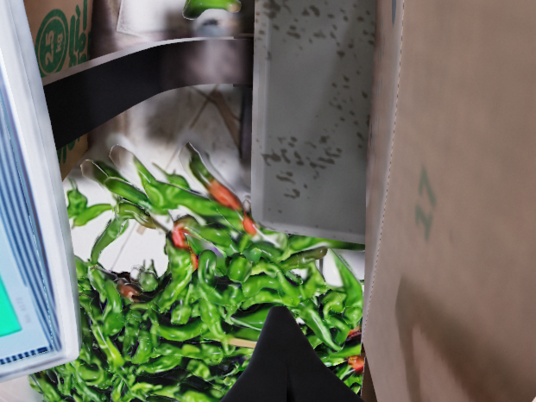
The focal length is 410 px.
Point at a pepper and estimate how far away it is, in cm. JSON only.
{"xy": [203, 180], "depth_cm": 47.9}
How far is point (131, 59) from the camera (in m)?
0.289
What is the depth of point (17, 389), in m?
0.917
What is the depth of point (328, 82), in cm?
30.9
